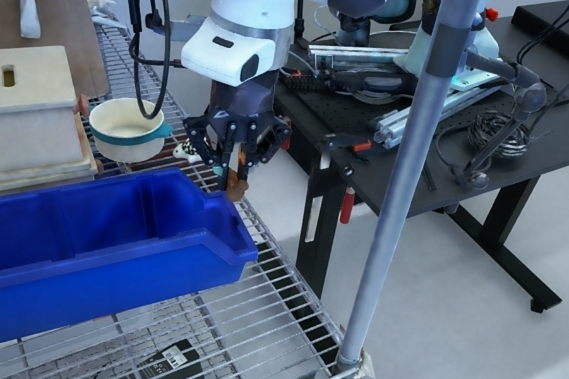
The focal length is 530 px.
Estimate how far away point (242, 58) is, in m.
0.518
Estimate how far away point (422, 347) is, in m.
1.612
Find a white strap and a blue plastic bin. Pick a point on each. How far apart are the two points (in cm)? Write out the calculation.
White strap: at (31, 16), depth ≈ 91.4 cm
Blue plastic bin: at (48, 261), depth ≈ 58.8 cm
Offset in the image plane ≈ 46.0 cm
Depth offset = 91.4 − 58.8 = 32.6 cm
Straight-line distance = √(offset in the image plane² + depth offset²) = √(46.0² + 32.6²) = 56.4 cm
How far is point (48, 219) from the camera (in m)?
0.690
